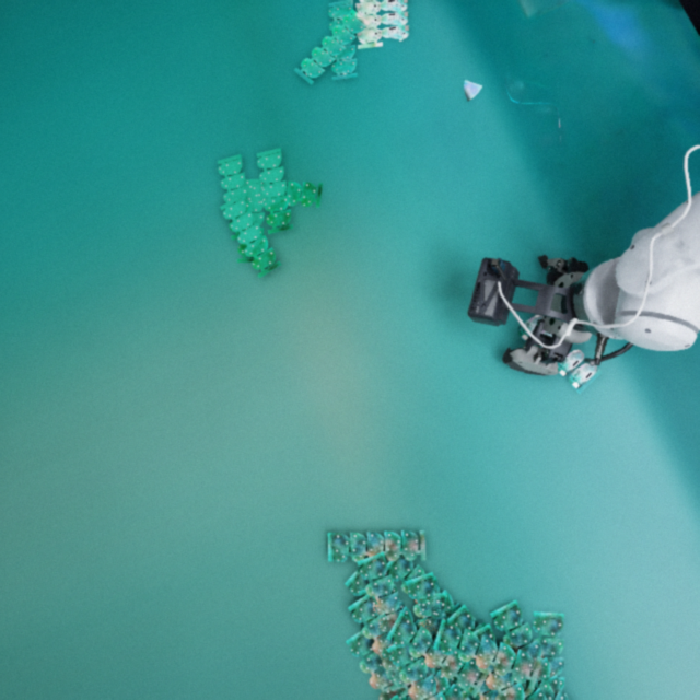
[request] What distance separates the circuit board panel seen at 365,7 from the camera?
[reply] 1097 mm
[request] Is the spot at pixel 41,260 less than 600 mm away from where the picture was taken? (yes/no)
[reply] no
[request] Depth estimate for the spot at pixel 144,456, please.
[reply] 1036 mm
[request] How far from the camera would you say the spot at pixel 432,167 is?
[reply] 1039 mm
